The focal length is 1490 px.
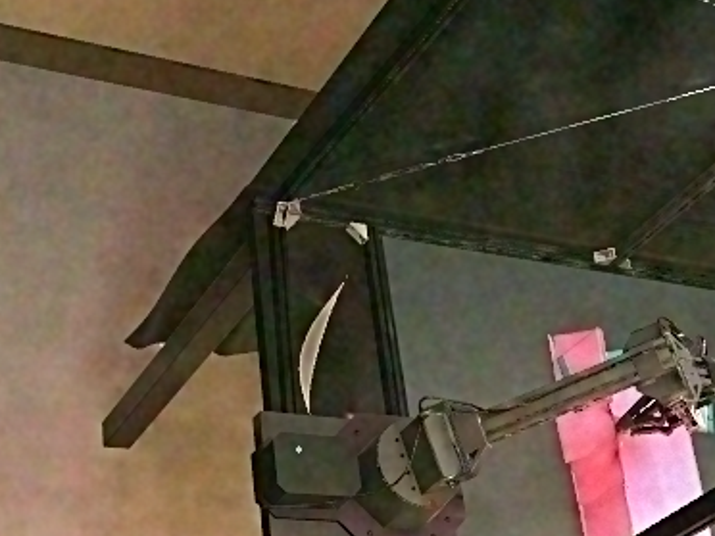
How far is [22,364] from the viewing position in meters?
2.71

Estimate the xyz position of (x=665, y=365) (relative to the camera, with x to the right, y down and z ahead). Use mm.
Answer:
(380, 120, 1804)

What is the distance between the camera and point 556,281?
233.4 cm

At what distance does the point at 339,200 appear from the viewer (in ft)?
7.11

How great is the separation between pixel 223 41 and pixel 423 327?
1084 mm

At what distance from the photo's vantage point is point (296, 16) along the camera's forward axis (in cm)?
299.1

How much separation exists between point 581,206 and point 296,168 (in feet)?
1.51

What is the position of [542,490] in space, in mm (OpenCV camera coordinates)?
(268, 322, 2120)

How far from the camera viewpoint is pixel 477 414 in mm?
1857

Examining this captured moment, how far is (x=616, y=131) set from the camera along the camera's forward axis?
2.08 meters

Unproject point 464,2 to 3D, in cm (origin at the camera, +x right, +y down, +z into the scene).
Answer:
(12.6, -30.9, 175.3)

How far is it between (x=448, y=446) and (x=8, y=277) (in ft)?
3.95

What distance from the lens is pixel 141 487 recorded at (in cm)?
269.5

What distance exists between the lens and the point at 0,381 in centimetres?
267.8

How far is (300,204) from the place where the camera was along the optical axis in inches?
84.68
